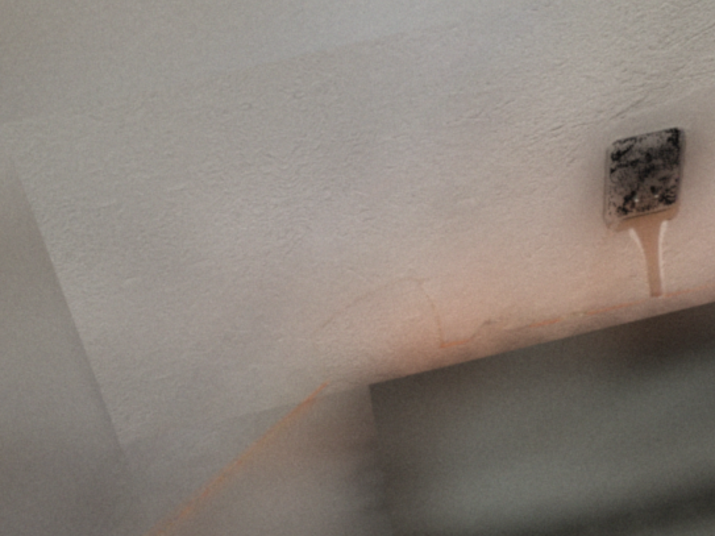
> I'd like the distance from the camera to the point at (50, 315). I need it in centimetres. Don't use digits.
one hundred forty-eight centimetres
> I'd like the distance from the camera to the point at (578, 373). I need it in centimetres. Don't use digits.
one hundred seventy-three centimetres
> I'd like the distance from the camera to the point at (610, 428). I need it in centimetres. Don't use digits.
one hundred eighty-three centimetres
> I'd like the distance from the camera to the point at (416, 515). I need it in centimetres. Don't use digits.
one hundred eighty-seven centimetres
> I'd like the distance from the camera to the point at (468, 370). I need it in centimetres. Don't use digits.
one hundred sixty-nine centimetres
